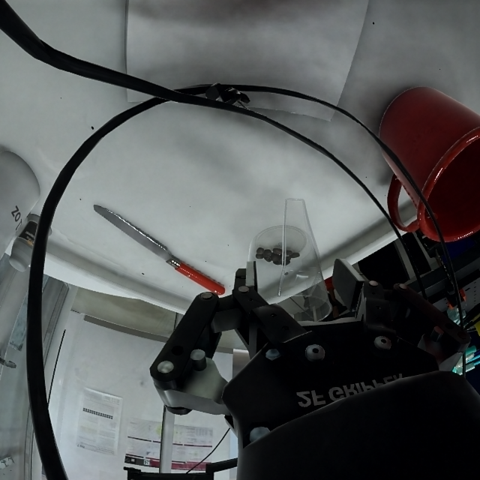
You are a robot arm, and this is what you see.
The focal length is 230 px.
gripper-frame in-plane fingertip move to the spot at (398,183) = 0.09 m right, 0.07 m up.
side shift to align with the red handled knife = 0.14 m left.
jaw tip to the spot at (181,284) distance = 0.22 m.
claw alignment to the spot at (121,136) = 0.13 m left, 0.10 m up.
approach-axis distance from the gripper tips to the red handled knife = 0.09 m.
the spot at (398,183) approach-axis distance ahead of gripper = 0.02 m.
